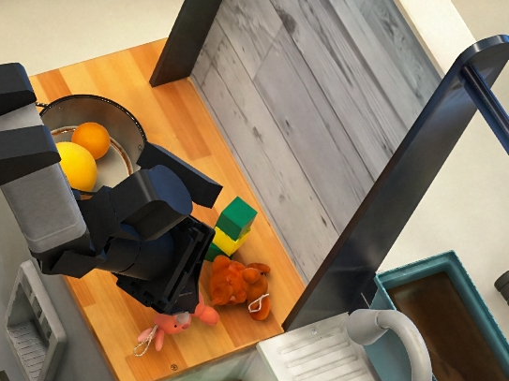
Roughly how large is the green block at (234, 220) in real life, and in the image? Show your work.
Real size ≈ 4.0 cm
Edge pixels: (224, 233), (248, 204)
Size in the image = √((248 - 224)² + (233 - 204)²) = 38 px
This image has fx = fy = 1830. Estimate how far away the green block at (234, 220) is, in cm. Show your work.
Depth = focal length × real size / size in the image = 1830 × 4.0 / 38 = 192.6 cm
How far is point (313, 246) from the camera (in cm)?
200.2
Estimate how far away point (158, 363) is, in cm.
195.6
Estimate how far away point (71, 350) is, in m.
2.068
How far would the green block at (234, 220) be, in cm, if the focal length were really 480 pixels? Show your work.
Depth = focal length × real size / size in the image = 480 × 4.0 / 38 = 50.5 cm
